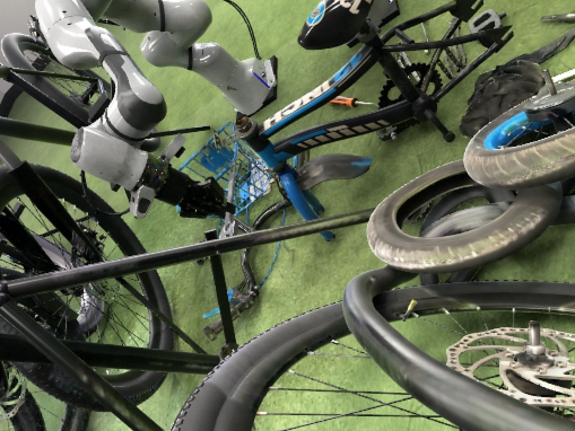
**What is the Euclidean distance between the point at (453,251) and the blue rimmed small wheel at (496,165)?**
about 138 millimetres

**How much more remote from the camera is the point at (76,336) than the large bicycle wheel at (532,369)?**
about 1118 millimetres

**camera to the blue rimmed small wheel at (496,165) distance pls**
about 729 millimetres

